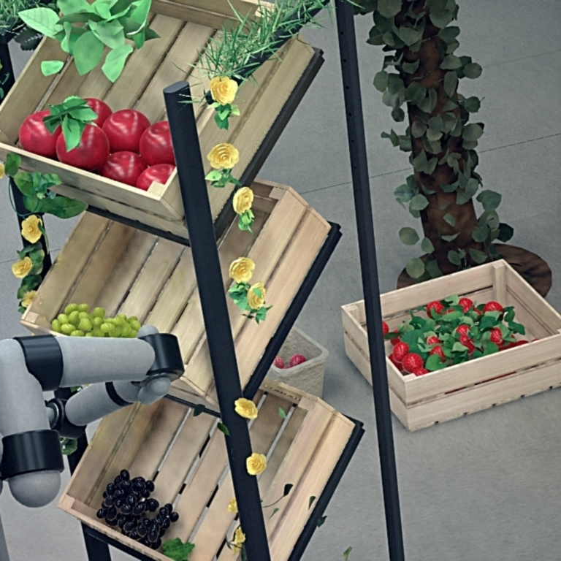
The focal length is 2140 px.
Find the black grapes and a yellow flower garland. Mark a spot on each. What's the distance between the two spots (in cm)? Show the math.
Black grapes: pixel (124, 500), depth: about 406.1 cm
Yellow flower garland: pixel (36, 259), depth: about 384.2 cm
Difference in the image plane: about 47.9 cm
Depth difference = 406.1 - 384.2 = 21.9 cm
Straight-line distance = sqrt(difference in the image plane^2 + depth difference^2) = sqrt(47.9^2 + 21.9^2) = 52.7 cm
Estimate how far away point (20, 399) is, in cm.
322.6
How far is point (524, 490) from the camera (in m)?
4.715
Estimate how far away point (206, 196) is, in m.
3.438
